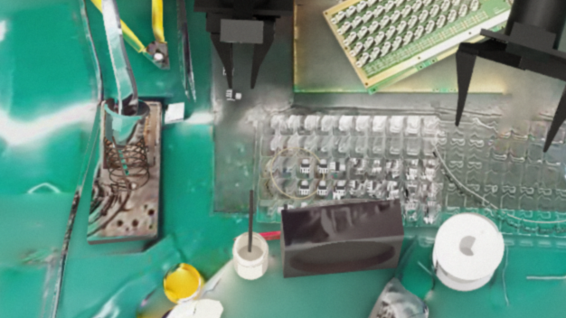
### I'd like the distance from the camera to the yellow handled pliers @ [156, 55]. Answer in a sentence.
Its depth is about 2.16 metres.

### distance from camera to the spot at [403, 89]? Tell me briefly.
Maybe 2.16 metres.

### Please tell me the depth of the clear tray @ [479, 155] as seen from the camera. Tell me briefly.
2.13 metres from the camera.

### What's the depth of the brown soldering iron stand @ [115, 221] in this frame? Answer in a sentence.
Its depth is about 2.09 metres.

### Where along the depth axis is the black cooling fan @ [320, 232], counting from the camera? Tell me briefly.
Maybe 1.98 metres.

